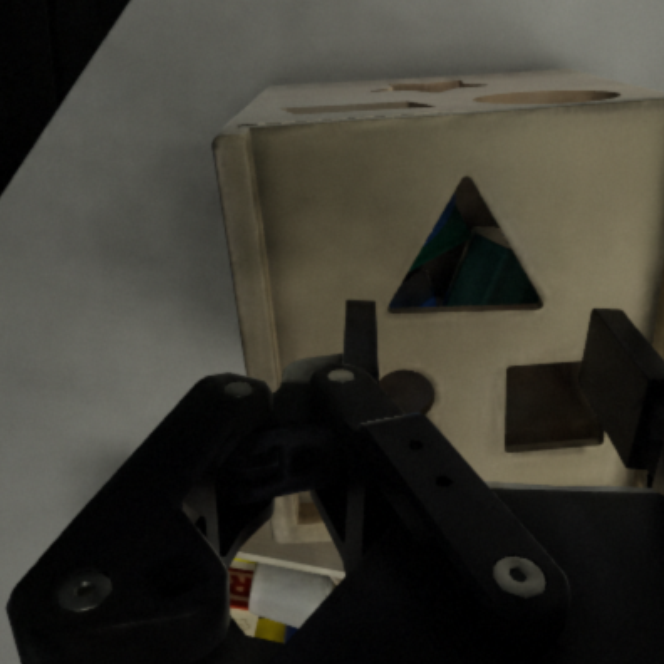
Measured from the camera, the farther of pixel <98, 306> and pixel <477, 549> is pixel <98, 306>.
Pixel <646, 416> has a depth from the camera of 13.3 cm.
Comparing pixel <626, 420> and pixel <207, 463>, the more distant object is pixel <626, 420>.
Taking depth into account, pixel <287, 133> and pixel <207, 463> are 11.7 cm apart.
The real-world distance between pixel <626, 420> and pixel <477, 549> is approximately 7.7 cm.
